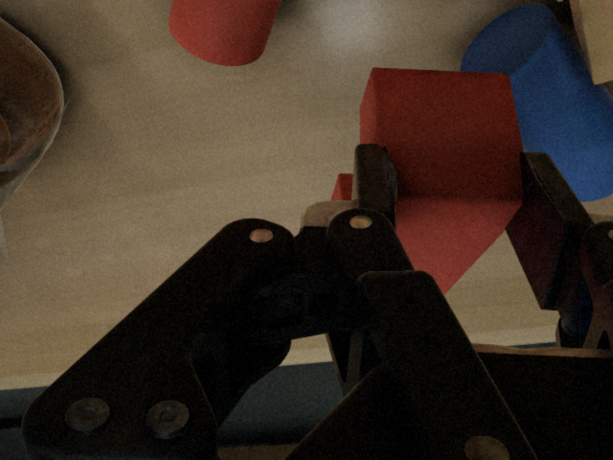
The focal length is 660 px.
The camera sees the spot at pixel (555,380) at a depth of 93 mm.
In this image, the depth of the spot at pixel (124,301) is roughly 420 mm.
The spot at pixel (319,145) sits 310 mm from the camera.
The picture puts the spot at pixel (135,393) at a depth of 85 mm.
